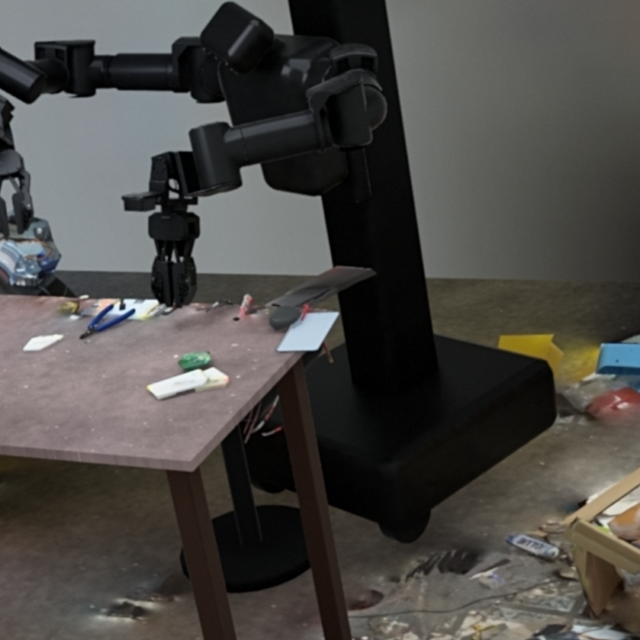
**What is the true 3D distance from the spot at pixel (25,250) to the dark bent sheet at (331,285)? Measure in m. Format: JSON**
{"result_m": 0.86}

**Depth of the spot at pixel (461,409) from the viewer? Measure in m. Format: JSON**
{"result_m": 3.46}

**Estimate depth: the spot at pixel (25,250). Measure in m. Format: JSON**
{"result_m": 3.55}

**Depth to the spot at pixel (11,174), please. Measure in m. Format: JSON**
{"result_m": 3.18}

